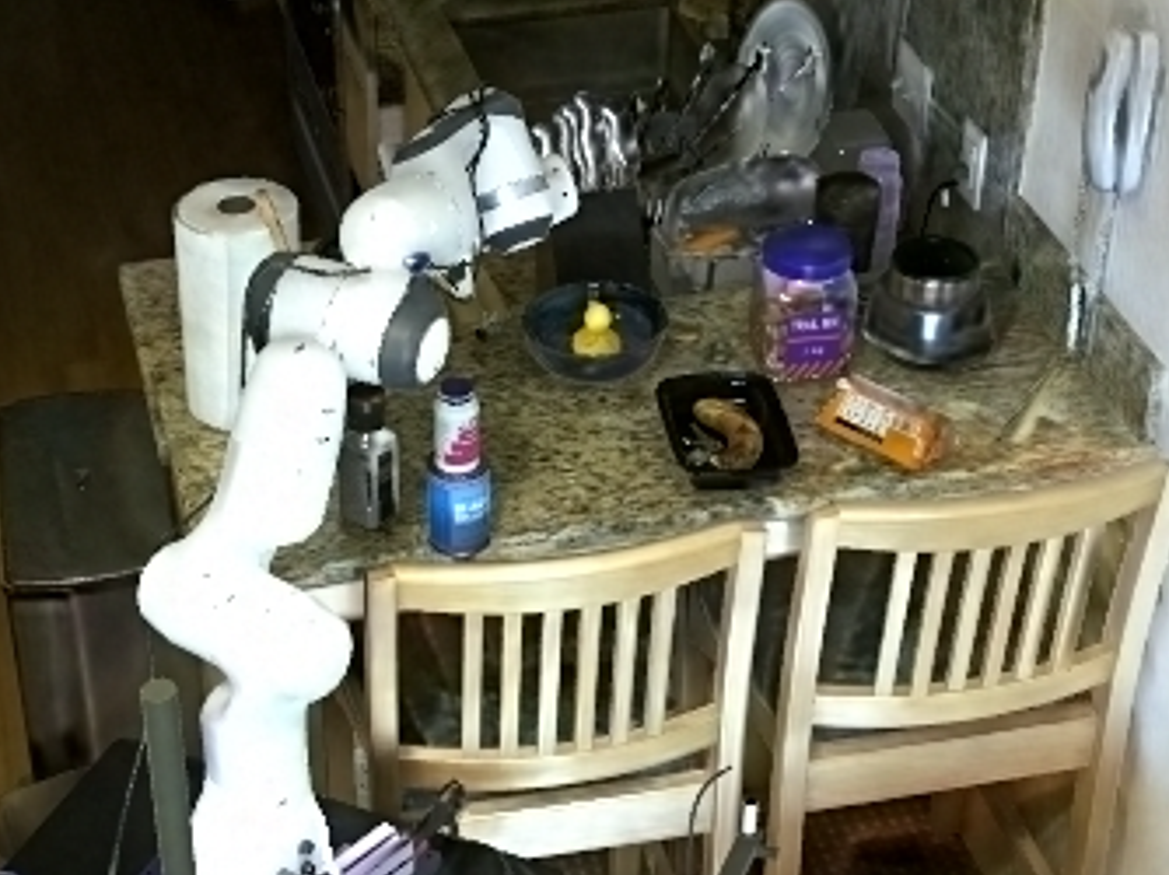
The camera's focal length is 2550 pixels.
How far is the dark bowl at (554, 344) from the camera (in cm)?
333.3
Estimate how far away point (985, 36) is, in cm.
347.9
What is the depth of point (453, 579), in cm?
286.9
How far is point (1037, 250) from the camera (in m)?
3.413
